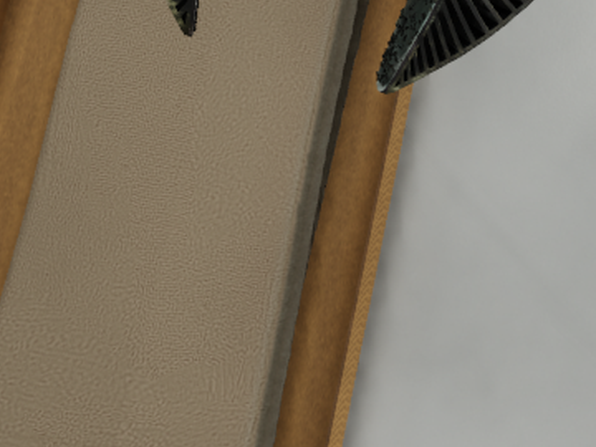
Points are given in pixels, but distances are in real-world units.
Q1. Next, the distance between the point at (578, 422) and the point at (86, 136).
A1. 361 mm

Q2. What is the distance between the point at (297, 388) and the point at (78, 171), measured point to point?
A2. 184 mm

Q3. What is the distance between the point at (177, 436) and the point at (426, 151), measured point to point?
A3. 227 mm

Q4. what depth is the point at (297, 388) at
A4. 420 mm

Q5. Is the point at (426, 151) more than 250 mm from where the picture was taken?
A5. yes

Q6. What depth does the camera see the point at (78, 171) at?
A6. 403 mm

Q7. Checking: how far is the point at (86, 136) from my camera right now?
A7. 402 mm

